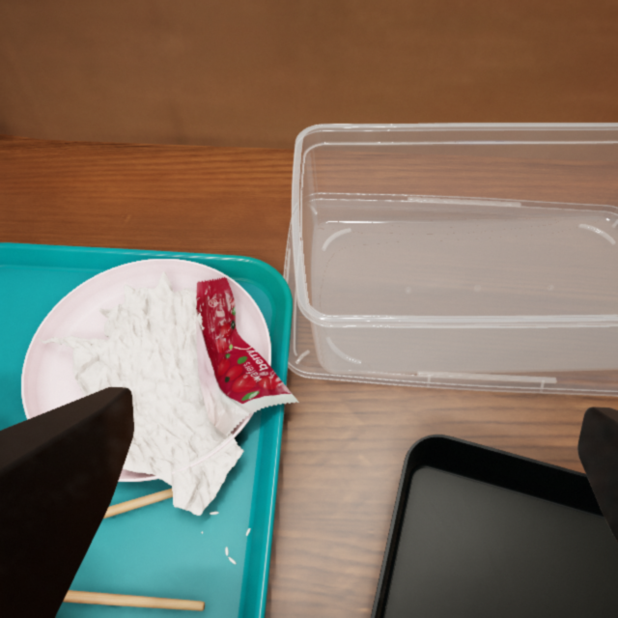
How far off is the clear plastic bin at (x=419, y=281) from whoever took this picture?
[A] 107.7 centimetres
[B] 49.3 centimetres
[B] 49.3 centimetres
Depth of the wooden chopstick at (x=199, y=605) from the viewer?
[A] 35.8 centimetres
[B] 23.2 centimetres
[A] 35.8 centimetres
Identify the one closer to the camera: the spot at pixel (x=423, y=609) or the red plastic wrapper at (x=227, y=355).
[A] the red plastic wrapper at (x=227, y=355)
[B] the spot at pixel (x=423, y=609)
[B] the spot at pixel (x=423, y=609)
Is the spot at pixel (x=269, y=296) set back farther from the camera than the spot at pixel (x=443, y=532)?
[A] No
[B] Yes
[B] Yes
Quick check: how far is the red plastic wrapper at (x=227, y=355) from the clear plastic bin at (x=419, y=281)?
[A] 17.7 centimetres
[B] 37.4 centimetres
[A] 17.7 centimetres
From this vantage point, how far off is the spot at pixel (x=352, y=593)?
[A] 77.7 centimetres
[B] 37.3 centimetres
[B] 37.3 centimetres
Could you tell me how far apart the wooden chopstick at (x=199, y=605) and the spot at pixel (x=443, y=532) really are?
[A] 27.4 centimetres
[B] 44.8 centimetres
[C] 16.7 centimetres
[C] 16.7 centimetres
